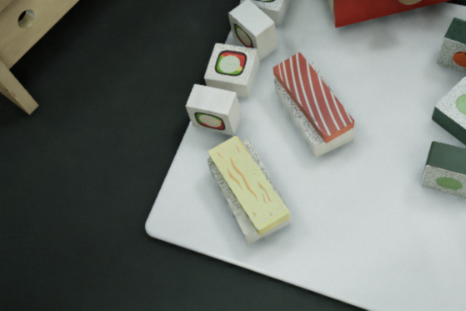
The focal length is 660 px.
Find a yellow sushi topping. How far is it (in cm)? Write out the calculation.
Pixel: (236, 170)
Edge pixels: (222, 142), (275, 225)
Size in the image = √((275 - 222)² + (225 - 142)²) = 98 px
Actual size ≈ 7.6 cm
Distance from the camera = focal length · actual size / size in the image = 660 · 7.6 / 98 = 51.2 cm
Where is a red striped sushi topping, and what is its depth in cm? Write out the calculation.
Pixel: (309, 82)
Edge pixels: (299, 108), (327, 86)
Size in the image = √((327 - 299)² + (108 - 86)²) = 36 px
Actual size ≈ 2.7 cm
Distance from the camera = focal length · actual size / size in the image = 660 · 2.7 / 36 = 49.5 cm
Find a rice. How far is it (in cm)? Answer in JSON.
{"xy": [298, 118], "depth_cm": 51.1}
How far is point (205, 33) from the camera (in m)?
0.600
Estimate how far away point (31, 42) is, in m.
0.550
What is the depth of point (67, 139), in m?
0.573
